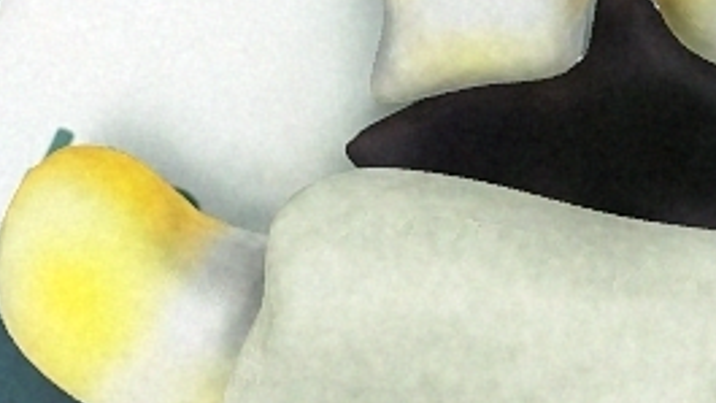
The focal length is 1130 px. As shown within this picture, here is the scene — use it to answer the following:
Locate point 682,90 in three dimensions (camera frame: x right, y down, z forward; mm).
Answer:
(44, -15, 150)

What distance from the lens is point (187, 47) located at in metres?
0.186

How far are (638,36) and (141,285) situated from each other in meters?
0.077

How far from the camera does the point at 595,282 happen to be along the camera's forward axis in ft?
0.469

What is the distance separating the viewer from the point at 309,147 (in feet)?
0.609

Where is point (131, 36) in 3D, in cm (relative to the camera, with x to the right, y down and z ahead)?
(-3.6, -2.6, 18.8)

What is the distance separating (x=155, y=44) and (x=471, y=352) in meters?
0.079

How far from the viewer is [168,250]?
0.166 meters

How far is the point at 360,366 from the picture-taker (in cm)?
14.2

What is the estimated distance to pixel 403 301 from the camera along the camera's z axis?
14.2 centimetres

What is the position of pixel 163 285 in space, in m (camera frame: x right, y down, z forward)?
(-0.027, 0.012, 0.164)

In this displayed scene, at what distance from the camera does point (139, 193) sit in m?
0.168

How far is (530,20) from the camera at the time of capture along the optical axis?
5.82 inches

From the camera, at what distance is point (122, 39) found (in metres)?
0.188
